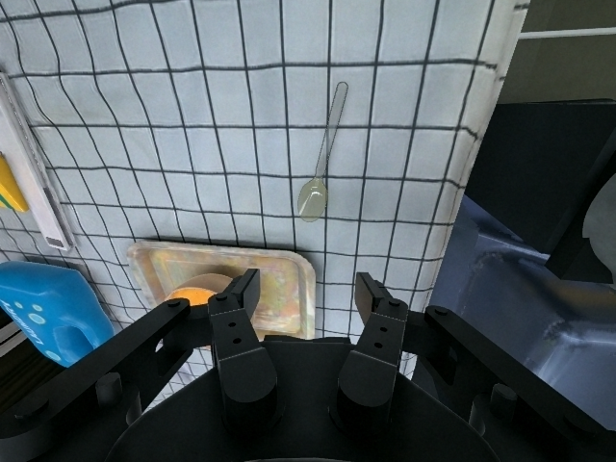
How far to go forward till I'm level with the white folding stand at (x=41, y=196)? Round it. -> 6 in
Before grasping the spoon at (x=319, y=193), what lateral and vertical alignment move is needed? Round it. -> right by 0 in / up by 2 in
Say the move that gets the fingers lined up with the white folding stand. Round it. -> left by 13 in / up by 2 in
Where do I need to move, side to side and up and down, to be pointing at the point at (x=73, y=229)? Round it. -> left by 13 in / up by 0 in
Quick one: gripper-relative move to the point at (x=220, y=291), all three components? Round it. -> left by 4 in / down by 2 in / forward by 4 in
how much further does the gripper need to advance to be level with the spoon
Round it. -> 4 in
Give the distance from the end effector fingertips to the point at (x=75, y=184). Round it. -> 13 in
How far ahead of the fingertips is the point at (x=73, y=229), measured along the gripper's pointing direction? Round it. -> 7 in
